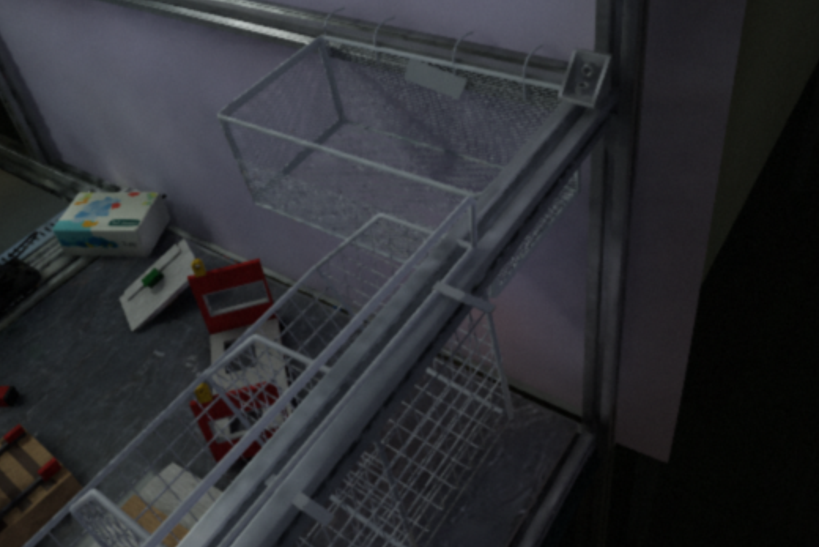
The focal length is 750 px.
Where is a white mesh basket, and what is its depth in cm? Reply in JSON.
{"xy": [413, 73], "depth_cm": 65.4}
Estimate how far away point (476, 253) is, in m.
0.43
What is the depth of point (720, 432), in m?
1.57
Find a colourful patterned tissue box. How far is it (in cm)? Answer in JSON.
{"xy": [148, 215], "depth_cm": 108.1}
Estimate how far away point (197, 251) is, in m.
1.08
